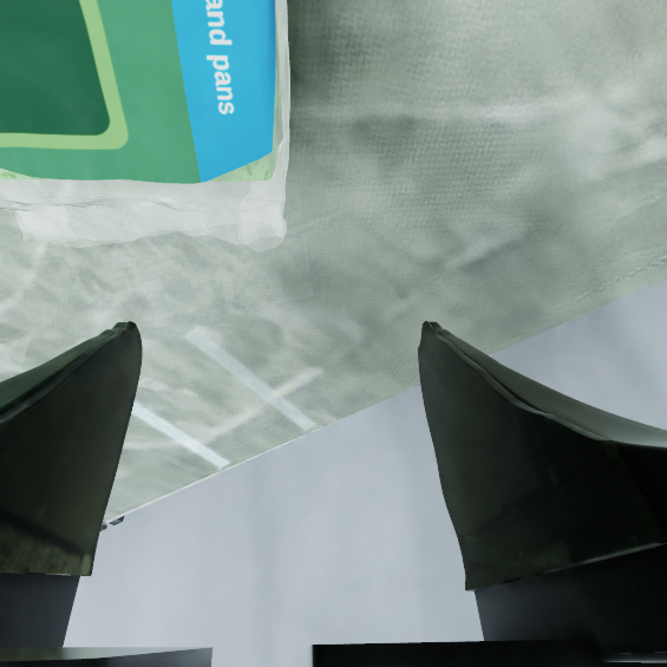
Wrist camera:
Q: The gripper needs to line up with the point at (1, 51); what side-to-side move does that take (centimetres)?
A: left 5.0 centimetres
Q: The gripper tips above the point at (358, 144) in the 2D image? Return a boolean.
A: false
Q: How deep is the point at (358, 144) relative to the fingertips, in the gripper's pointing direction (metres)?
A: 0.062 metres
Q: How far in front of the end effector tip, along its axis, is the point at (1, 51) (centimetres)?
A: 1.7 centimetres
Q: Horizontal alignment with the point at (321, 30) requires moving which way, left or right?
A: right
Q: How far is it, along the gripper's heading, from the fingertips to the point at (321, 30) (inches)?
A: 2.8 inches
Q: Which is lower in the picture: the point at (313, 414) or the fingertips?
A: the point at (313, 414)
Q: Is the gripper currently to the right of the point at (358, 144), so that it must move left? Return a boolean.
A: false
